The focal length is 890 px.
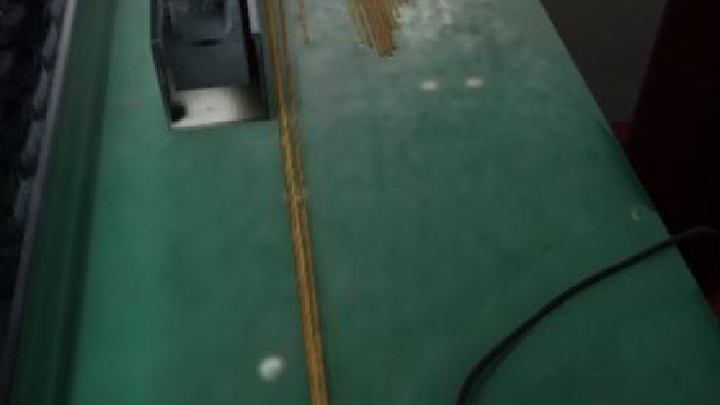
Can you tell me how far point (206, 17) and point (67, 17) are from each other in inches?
2.96

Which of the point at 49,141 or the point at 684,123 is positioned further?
the point at 684,123

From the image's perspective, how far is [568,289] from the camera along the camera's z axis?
425 millimetres

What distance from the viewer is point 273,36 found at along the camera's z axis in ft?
1.839

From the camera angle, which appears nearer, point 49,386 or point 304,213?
point 49,386

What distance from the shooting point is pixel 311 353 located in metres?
0.400

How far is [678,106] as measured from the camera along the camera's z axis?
2.628 ft

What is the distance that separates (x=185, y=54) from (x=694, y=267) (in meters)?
0.639

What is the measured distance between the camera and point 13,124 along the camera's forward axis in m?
0.416

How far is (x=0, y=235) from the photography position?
1.306ft

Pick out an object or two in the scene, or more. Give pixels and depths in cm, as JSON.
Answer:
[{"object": "black cable", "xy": [529, 324], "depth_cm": 41.1}]

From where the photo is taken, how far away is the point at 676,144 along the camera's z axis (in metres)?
0.825

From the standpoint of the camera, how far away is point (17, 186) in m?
0.400

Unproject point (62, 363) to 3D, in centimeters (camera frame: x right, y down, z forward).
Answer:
(-13.0, 7.0, 38.6)

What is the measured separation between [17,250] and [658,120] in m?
0.615

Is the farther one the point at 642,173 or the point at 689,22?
the point at 642,173

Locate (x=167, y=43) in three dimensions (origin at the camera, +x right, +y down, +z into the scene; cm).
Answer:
(-11.0, -9.1, 50.8)

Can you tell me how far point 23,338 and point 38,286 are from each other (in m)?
0.031
